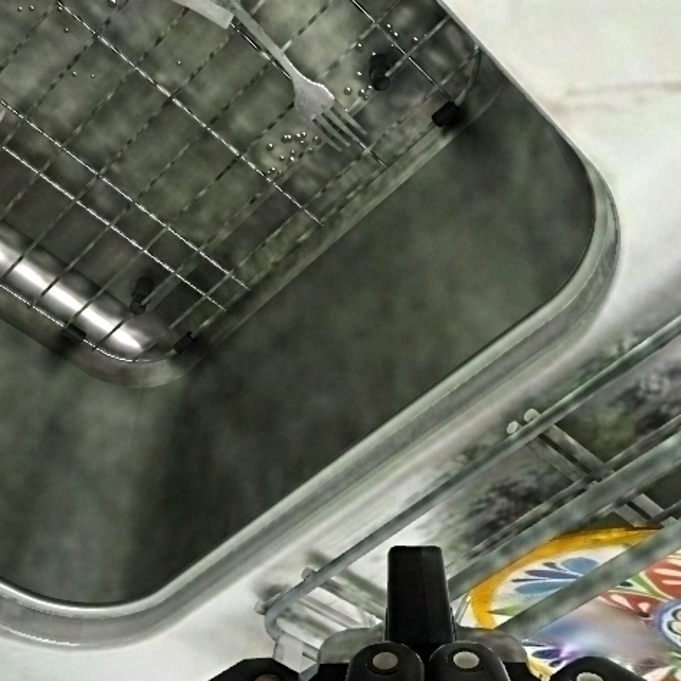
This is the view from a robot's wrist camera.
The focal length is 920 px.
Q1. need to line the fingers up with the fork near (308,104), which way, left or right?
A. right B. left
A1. B

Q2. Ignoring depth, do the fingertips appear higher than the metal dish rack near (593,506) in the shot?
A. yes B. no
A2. B

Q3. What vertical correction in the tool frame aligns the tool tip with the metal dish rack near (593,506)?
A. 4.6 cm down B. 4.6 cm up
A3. A

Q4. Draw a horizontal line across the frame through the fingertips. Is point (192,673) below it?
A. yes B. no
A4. A

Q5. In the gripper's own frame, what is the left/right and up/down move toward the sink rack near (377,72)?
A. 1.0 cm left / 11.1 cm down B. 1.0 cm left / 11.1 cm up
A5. B

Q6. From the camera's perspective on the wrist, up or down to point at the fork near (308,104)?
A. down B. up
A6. B

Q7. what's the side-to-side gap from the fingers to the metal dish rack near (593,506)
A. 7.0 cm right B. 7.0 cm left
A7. A

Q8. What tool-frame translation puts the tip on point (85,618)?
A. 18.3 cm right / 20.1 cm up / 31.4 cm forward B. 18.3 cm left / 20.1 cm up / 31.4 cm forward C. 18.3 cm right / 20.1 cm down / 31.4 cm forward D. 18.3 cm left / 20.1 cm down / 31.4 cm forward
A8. D

